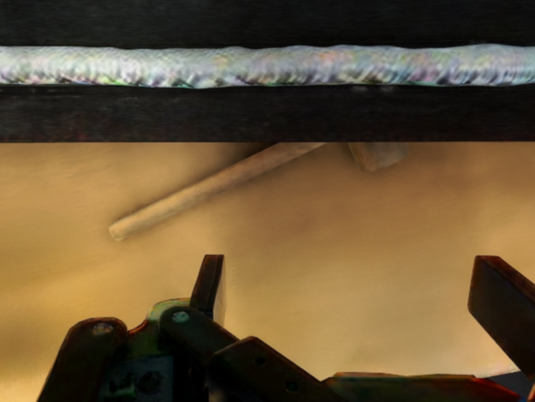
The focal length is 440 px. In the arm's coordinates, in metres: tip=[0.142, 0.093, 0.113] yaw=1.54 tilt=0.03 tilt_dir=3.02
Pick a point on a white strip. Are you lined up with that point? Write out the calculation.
White strip: at (264, 71)
Where the gripper would land: (306, 192)
Error right in the picture ≈ -0.027 m
Error up in the picture ≈ 0.071 m
Picture right, in the arm's axes = (cos(yaw), sin(yaw)) = (cos(1.54), sin(1.54)) = (0.031, 1.000)
Picture up, in the arm's axes = (-sin(yaw), cos(yaw)) = (-1.000, 0.031)
Move = error right × picture right + error up × picture up = -0.027 × (0.031, 1.000) + 0.071 × (-1.000, 0.031) = (-0.072, -0.025) m
Goal = tip + move = (0.142, 0.093) + (-0.072, -0.025) = (0.070, 0.068) m
Length of the move = √((-0.072)² + (-0.025)²) = 0.076 m
Lined up (within 0.02 m)? 0.076 ≥ 0.02, so no
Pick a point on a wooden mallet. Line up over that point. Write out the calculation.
Wooden mallet: at (169, 206)
Where the gripper would land: (306, 192)
Error right in the picture ≈ -0.082 m
Error up in the picture ≈ -0.004 m
Picture right, in the arm's axes = (cos(yaw), sin(yaw)) = (cos(1.54), sin(1.54)) = (0.031, 1.000)
Picture up, in the arm's axes = (-sin(yaw), cos(yaw)) = (-1.000, 0.031)
Move = error right × picture right + error up × picture up = -0.082 × (0.031, 1.000) + (-0.004) × (-1.000, 0.031) = (0.001, -0.082) m
Goal = tip + move = (0.142, 0.093) + (0.001, -0.082) = (0.143, 0.011) m
Length of the move = √(0.001² + (-0.082)²) = 0.082 m
Lined up before moving (within 0.02 m)? 0.082 ≥ 0.02, so no
